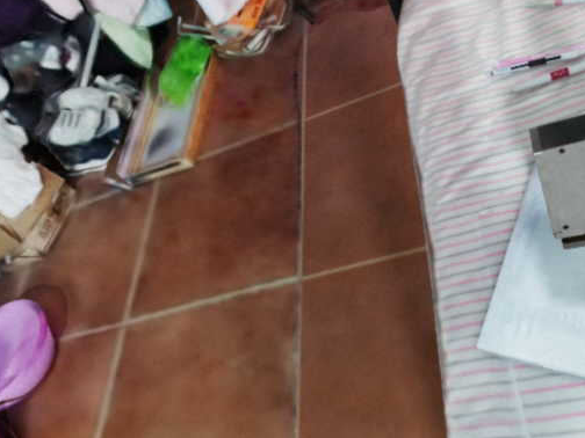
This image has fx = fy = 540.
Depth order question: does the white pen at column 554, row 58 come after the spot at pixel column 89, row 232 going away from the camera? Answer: No
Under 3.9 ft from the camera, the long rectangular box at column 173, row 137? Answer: No
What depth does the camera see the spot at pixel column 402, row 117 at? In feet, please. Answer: 5.2
